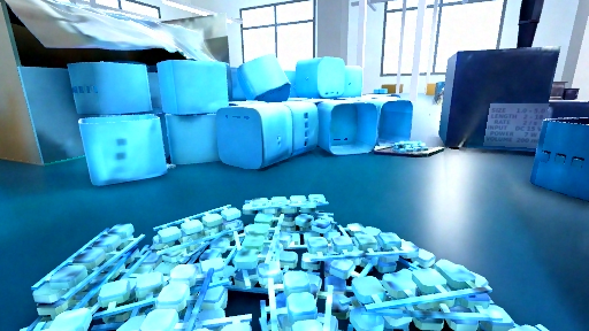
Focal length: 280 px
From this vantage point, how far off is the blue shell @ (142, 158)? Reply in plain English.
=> I'd say 309 mm.
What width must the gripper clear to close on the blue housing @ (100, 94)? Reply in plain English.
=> It measures about 65 mm.
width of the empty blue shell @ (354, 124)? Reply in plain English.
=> Around 86 mm across.
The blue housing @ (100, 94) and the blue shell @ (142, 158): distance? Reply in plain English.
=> They're about 125 mm apart.
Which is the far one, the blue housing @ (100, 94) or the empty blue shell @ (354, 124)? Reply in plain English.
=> Looks like the empty blue shell.
